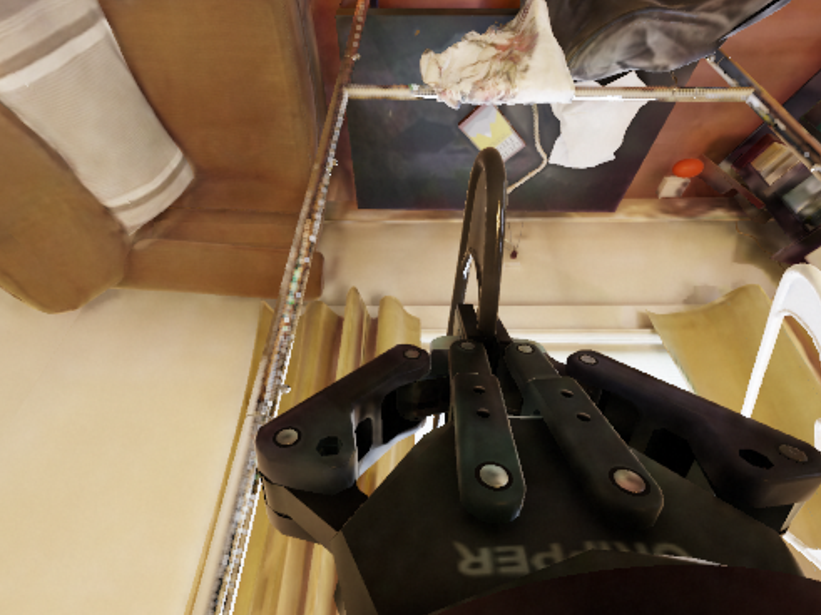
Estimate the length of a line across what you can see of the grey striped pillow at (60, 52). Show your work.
Real size ≈ 30.9 cm
Endpoints: (5, 107), (102, 11)
Apparent size = √((102 − 5)² + (107 − 11)²) = 136 px
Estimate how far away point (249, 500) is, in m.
0.287
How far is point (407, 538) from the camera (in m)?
0.067
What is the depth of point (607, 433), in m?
0.082
